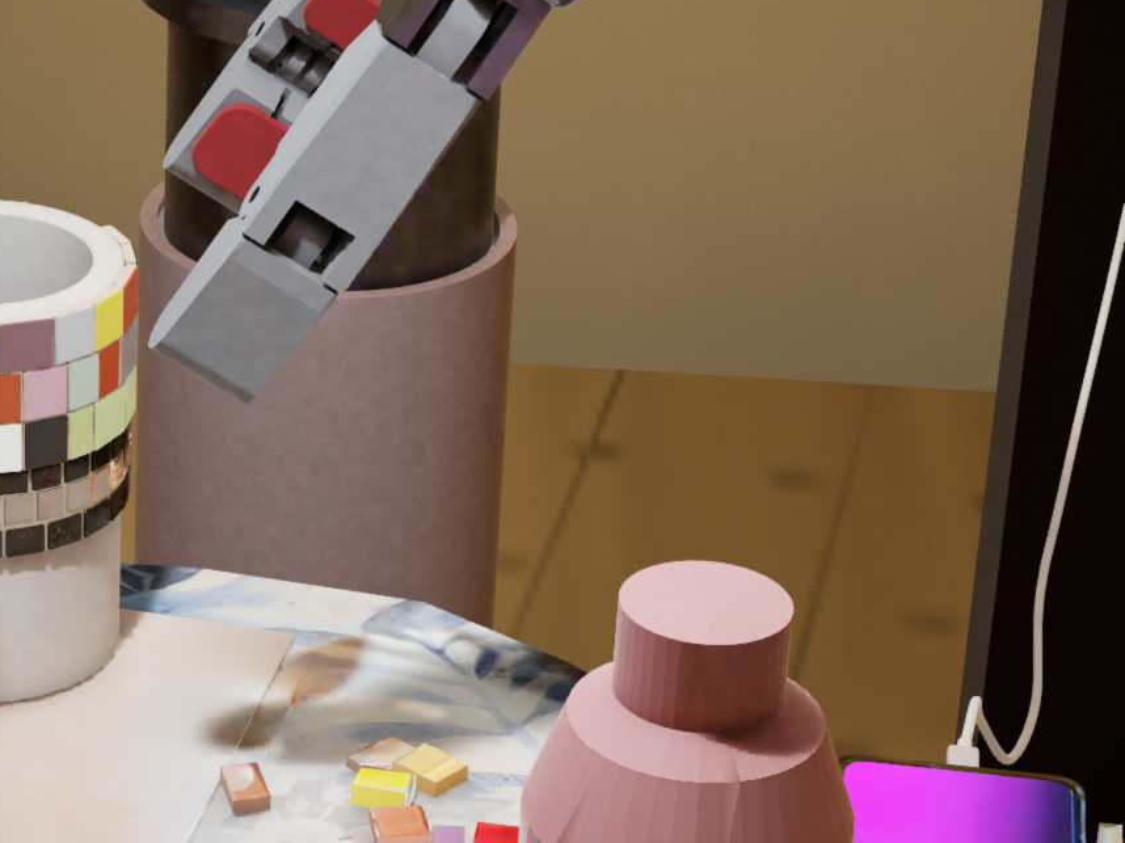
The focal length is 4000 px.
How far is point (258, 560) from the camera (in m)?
1.642
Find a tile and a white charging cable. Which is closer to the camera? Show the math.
Tile: pixel (391, 787), depth ≈ 128.7 cm
White charging cable: pixel (1037, 679), depth ≈ 155.9 cm
Depths: 128.7 < 155.9
Answer: tile
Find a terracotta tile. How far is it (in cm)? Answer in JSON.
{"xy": [247, 792], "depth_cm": 128.4}
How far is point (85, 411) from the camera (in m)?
1.300
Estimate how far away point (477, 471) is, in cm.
166.3
